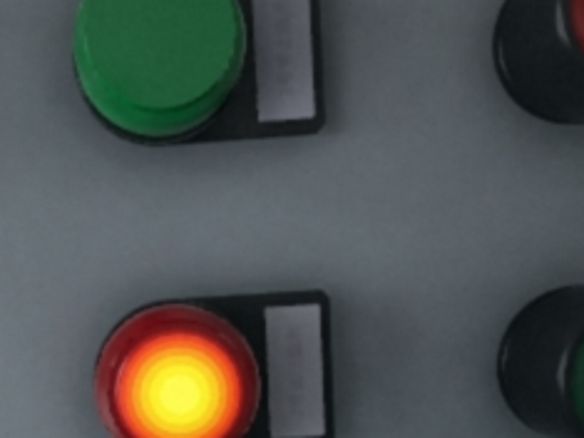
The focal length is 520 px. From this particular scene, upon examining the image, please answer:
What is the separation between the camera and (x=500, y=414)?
12.0 cm

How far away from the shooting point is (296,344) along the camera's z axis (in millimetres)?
105

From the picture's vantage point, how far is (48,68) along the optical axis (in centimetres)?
9.8

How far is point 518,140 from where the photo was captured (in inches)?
4.94

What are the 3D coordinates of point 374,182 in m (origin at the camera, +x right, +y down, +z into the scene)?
(0.013, -0.006, 0.116)

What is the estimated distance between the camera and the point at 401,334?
115 mm

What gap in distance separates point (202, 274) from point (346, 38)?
5.3 centimetres

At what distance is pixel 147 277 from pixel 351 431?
5.2 cm

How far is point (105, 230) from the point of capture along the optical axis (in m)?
0.099

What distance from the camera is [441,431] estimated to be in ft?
0.380

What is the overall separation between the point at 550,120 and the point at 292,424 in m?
0.077

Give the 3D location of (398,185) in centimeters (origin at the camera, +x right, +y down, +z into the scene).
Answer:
(1.8, -0.5, 11.7)

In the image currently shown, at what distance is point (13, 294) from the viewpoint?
92mm

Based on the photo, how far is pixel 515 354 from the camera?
11.6cm

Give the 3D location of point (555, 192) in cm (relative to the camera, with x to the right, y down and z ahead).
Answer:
(4.7, -0.3, 12.7)
